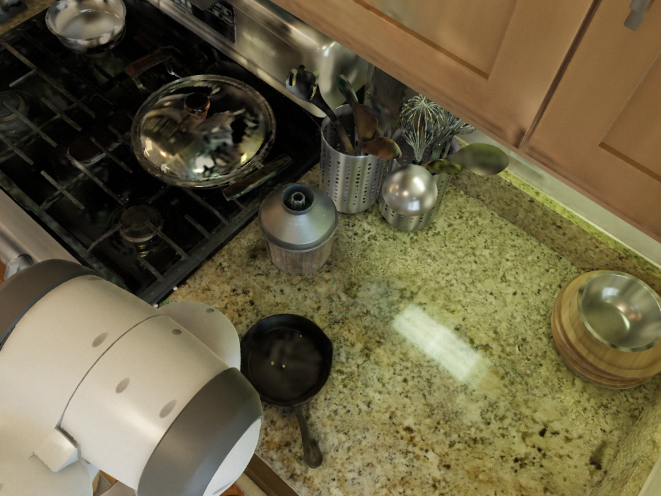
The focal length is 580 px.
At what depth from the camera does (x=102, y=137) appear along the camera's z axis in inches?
47.18

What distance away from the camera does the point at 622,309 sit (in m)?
0.966

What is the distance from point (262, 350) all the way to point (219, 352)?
0.505m

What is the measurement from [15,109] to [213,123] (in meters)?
0.455

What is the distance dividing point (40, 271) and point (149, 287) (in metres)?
0.628

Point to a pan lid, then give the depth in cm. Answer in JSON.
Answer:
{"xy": [190, 150], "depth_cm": 104.4}

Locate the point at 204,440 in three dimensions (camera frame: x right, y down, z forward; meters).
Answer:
(-0.078, 0.120, 0.360)

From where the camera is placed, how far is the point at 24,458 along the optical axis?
1.177ft

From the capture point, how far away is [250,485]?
3.030ft

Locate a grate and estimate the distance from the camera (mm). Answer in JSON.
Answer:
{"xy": [231, 227], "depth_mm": 1088}

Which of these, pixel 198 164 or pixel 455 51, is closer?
pixel 455 51

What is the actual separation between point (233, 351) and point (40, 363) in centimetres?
16.6

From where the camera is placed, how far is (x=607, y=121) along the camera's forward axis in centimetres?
49.1

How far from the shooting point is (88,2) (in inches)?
52.01

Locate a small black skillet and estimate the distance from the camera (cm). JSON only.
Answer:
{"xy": [271, 349], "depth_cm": 98.7}

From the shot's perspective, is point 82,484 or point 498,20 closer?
point 82,484

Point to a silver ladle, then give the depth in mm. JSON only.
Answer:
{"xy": [405, 185], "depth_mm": 880}

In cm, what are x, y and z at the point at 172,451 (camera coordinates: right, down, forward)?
(-9.8, 12.6, 35.6)

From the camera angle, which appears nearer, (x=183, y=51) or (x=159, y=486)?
(x=159, y=486)

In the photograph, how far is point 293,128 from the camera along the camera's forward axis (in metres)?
1.211

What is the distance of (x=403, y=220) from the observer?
1.090m
